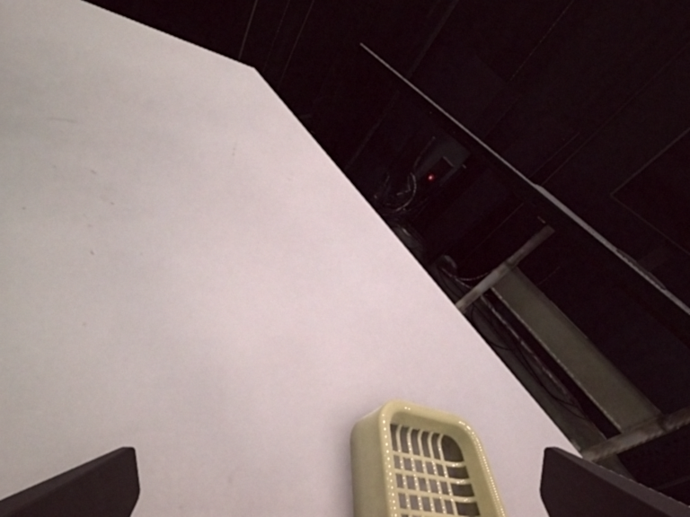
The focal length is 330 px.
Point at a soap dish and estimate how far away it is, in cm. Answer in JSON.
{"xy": [381, 500], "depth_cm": 17.1}
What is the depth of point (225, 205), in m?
0.32
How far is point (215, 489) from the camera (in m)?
0.16
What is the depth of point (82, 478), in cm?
6.4
